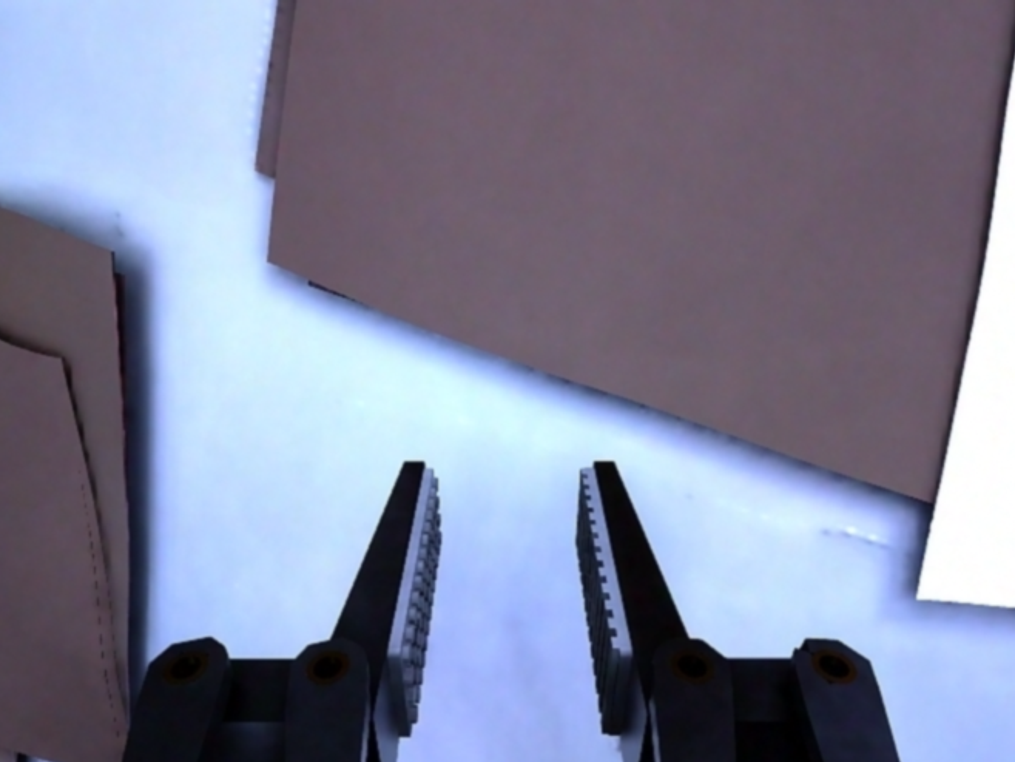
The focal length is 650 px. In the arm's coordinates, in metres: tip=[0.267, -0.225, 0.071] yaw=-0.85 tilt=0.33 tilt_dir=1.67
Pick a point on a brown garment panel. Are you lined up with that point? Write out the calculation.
Brown garment panel: pixel (3, 284)
Where the gripper would land: (585, 385)
Error right in the picture: about -0.266 m
Error up in the picture: about 0.032 m
Picture right, in the arm's axes = (cos(yaw), sin(yaw)) = (cos(-0.85), sin(-0.85)) = (0.660, -0.751)
Picture up, in the arm's axes = (-sin(yaw), cos(yaw)) = (0.751, 0.660)
Move = error right * picture right + error up * picture up = -0.266 * (0.660, -0.751) + 0.032 * (0.751, 0.660) = (-0.152, 0.221) m
Target = tip + move = (0.267, -0.225) + (-0.152, 0.221) = (0.115, -0.004) m
Distance to move = sqrt((-0.152)^2 + 0.221^2) = 0.268 m
Lined up (within 0.02 m)? 0.268 >= 0.02, so no
